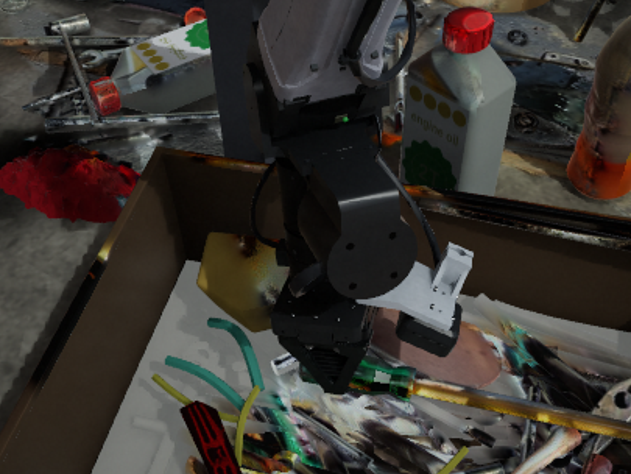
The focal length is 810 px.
Q1. From the teal cord seen at <214, 321>, how far is the long green-handled screwdriver seen at <365, 378>? Report lengths in centimetres.
A1. 13.3

Q2. How far away from the viewer does the teal cord seen at <214, 321> sit? Report lengths in centimetres.
A2. 66.4

Q3. What's the camera depth reading for the spot at pixel <585, 194>? Report lengths in centimetres.
A3. 84.7

Q4. Which is more close to camera, the spot at pixel <393, 217> or the spot at pixel <211, 446>?
A4. spot at pixel <393, 217>

Q5. From this vantage point, how far off is the grey oil bottle seen at <477, 86>? Report lengths in centimetres.
A5. 68.6

Q6. How far into the scene is the long green-handled screwdriver seen at <365, 378>, counting from the camera? Report lengths in centimetres.
A6. 62.4

Q7. Estimate depth: the spot at pixel <454, 406>. Report lengths in centimetres.
A7. 66.6

